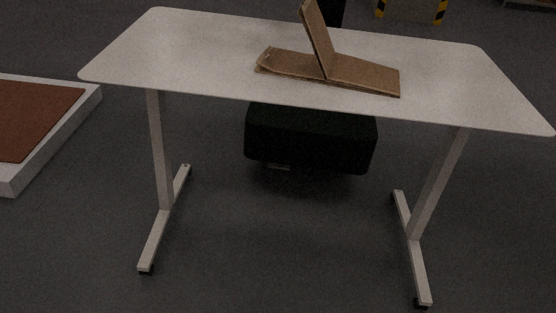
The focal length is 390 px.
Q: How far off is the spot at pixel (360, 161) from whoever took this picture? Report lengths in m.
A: Approx. 1.77 m.
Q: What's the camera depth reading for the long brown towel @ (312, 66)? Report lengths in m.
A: Approx. 1.11 m.
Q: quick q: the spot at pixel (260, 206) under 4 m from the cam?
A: Yes.
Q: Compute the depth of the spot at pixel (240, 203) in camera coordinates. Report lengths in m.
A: Approx. 1.77 m.
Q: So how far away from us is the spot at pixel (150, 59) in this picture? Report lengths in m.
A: Approx. 1.06 m.
